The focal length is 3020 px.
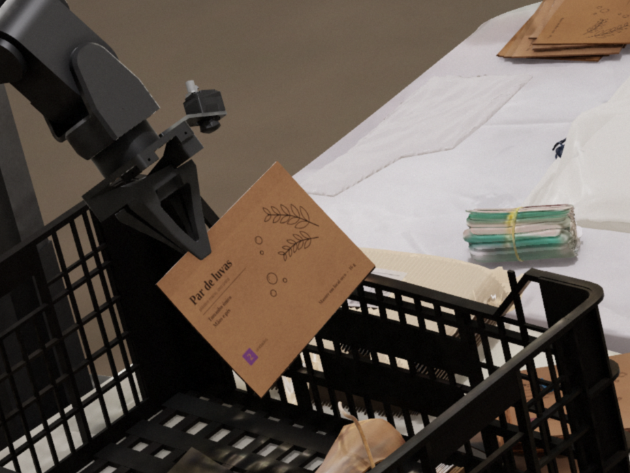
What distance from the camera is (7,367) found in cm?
274.7

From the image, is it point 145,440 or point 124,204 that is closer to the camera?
point 124,204

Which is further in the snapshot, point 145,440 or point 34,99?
point 145,440

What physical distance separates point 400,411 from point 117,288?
290 mm

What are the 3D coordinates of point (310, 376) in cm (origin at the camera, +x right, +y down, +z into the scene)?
(-0.4, 12.9, 277.6)

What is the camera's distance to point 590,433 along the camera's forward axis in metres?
2.47

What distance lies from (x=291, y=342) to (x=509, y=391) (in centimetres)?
22.5

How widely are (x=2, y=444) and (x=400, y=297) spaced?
0.95 m

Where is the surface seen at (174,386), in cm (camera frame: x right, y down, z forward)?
(-13.5, 14.4, 291.1)

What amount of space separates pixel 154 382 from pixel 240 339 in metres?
0.41

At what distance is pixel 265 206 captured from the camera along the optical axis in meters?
2.55

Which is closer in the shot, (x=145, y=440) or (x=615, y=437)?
(x=615, y=437)

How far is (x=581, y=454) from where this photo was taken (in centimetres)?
247.0

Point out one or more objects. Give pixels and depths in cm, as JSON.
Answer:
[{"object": "flat brown cardboard rectangle", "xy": [291, 286], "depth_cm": 253.4}, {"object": "black plastic crate", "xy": [571, 307], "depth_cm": 247.9}]

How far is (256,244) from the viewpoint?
2.53m

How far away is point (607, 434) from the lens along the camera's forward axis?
8.163ft

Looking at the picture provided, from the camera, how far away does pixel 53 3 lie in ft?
8.11

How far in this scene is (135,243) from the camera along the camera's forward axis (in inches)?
111.77
